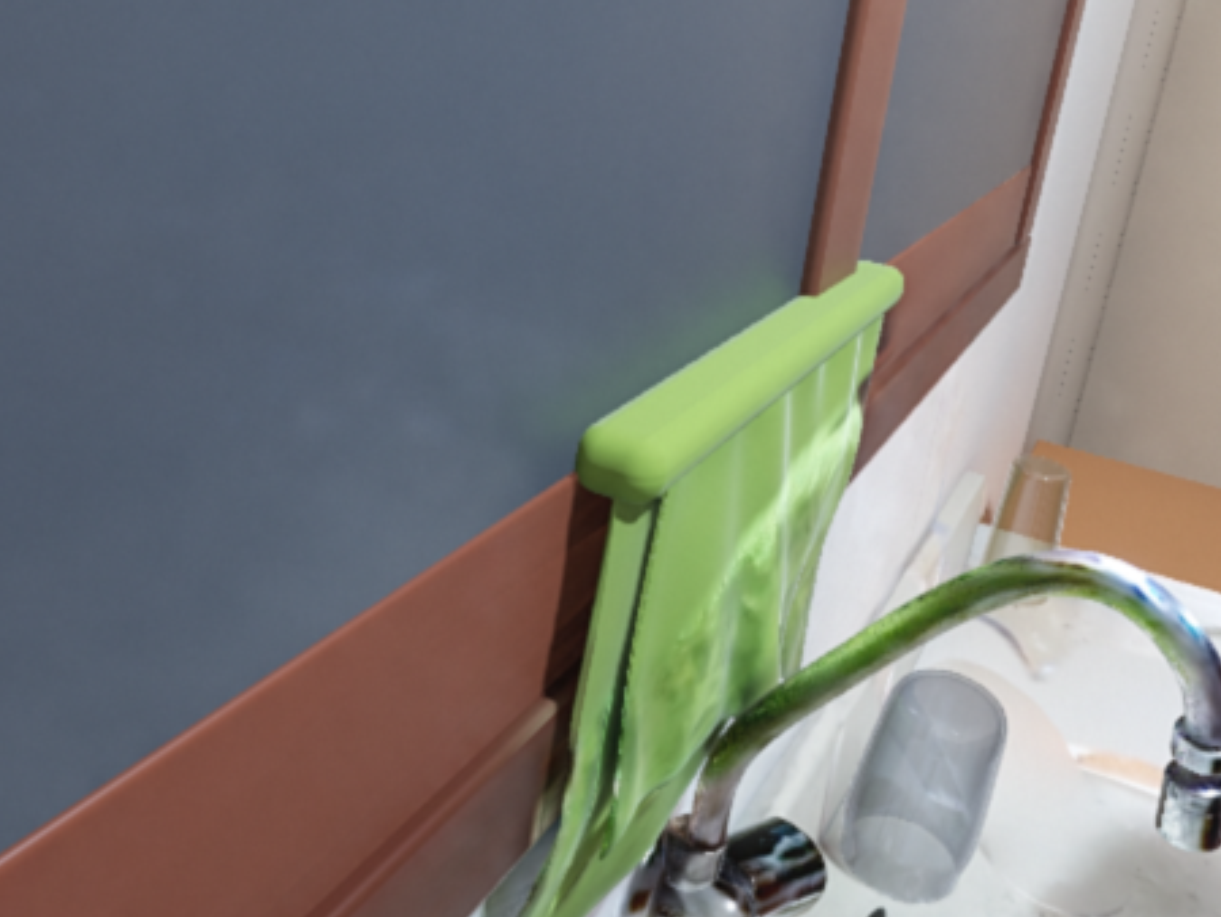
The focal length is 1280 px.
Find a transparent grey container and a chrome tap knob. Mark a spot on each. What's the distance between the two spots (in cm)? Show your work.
Transparent grey container: pixel (918, 774), depth ≈ 71.1 cm
Chrome tap knob: pixel (758, 864), depth ≈ 51.9 cm
Offset in the image plane ≈ 9.9 cm
Depth offset = 71.1 - 51.9 = 19.2 cm
Total distance = √(offset in the image plane² + depth offset²) = √(9.9² + 19.2²) = 21.6 cm
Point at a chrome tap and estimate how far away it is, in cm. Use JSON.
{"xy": [668, 877], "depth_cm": 51.2}
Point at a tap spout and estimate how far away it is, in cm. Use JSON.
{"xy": [1197, 809], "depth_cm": 41.6}
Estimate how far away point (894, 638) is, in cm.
44.4
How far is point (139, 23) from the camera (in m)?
0.170
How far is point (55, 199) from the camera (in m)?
0.165
